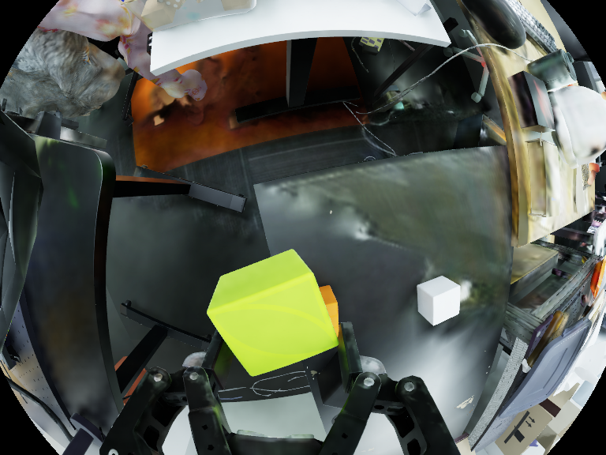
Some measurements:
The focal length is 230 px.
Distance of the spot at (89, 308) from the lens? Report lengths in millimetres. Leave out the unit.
125
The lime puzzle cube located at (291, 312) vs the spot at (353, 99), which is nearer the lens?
lime puzzle cube located at (291, 312)
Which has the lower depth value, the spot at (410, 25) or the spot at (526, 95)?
spot at (526, 95)
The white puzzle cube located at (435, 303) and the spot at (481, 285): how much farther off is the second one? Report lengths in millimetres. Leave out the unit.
70
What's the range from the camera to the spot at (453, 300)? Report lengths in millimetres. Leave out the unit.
292
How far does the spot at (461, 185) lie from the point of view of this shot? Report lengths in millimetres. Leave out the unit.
322
